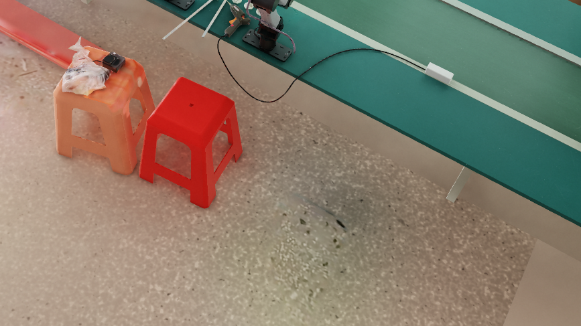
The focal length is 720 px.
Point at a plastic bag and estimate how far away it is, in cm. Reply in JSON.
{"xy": [84, 76], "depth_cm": 295.9}
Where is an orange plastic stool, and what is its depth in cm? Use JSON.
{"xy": [110, 117], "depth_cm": 299.2}
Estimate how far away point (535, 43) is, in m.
3.030
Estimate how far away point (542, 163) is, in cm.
267.1
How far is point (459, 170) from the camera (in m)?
3.478
